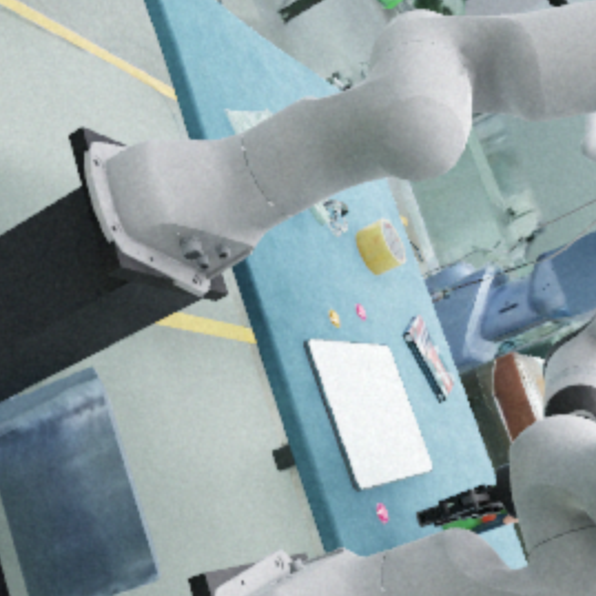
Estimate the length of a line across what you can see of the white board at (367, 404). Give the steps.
Physical size ≈ 23.0 cm
Edges: (345, 341), (394, 482)
Apparent size = √((394 − 345)² + (482 − 341)²) = 149 px
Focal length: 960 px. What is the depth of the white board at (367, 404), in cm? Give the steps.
Depth = focal length × physical size ÷ apparent size = 960 × 23.0 ÷ 149 = 148.2 cm
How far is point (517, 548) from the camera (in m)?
1.833
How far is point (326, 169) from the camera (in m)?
1.022
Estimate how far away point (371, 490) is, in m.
1.369
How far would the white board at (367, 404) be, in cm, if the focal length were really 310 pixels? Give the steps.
Depth = focal length × physical size ÷ apparent size = 310 × 23.0 ÷ 149 = 47.9 cm
